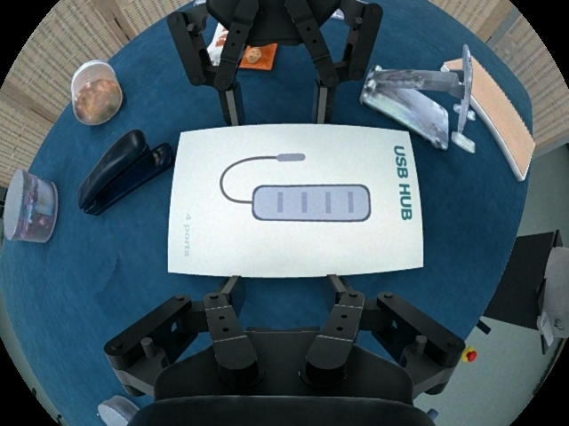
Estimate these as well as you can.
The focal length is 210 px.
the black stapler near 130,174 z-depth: 176 millimeters
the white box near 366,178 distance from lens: 148 millimeters
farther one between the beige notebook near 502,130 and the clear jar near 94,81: The beige notebook
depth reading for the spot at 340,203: 146 millimeters
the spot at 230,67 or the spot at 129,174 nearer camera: The spot at 230,67
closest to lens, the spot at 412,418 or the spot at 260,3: The spot at 412,418
